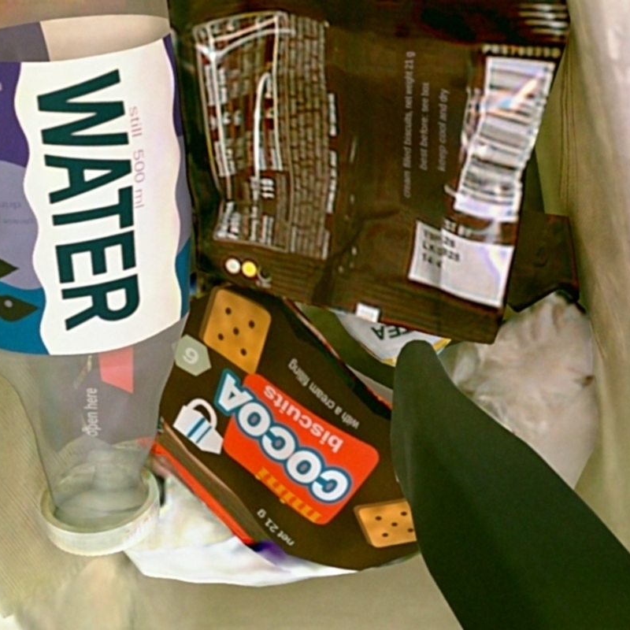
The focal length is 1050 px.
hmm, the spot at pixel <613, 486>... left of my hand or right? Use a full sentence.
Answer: To grasp the spot at pixel <613, 486>, the jaws have to slide right.
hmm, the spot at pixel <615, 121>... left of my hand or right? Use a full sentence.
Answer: To grasp the spot at pixel <615, 121>, the jaws have to slide right.
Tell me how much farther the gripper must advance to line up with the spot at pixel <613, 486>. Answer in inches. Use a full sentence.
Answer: Measured along the approach axis, the fingertips are short of the spot at pixel <613, 486> by 5 in.
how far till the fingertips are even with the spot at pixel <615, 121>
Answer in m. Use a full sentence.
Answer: Ignoring sideways offset, the spot at pixel <615, 121> is ahead of the fingertips along the tool axis by 0.09 m.
